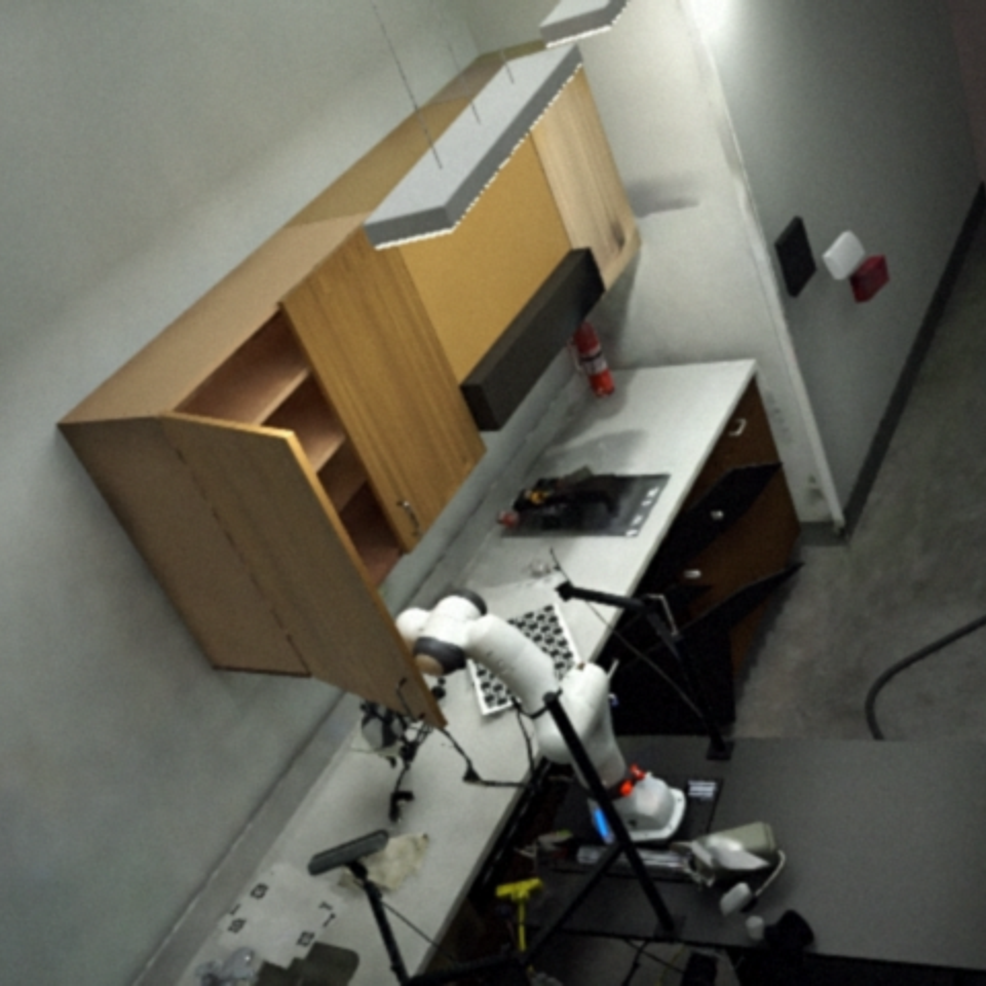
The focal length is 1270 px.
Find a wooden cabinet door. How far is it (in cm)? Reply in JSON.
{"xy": [307, 553], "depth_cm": 257.2}
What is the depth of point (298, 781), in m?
3.43
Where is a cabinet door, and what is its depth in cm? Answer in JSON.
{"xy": [436, 434], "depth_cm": 340.2}
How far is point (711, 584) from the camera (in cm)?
418.0
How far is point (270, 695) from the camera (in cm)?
336.6
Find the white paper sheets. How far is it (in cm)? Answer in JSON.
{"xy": [296, 915], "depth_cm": 310.0}
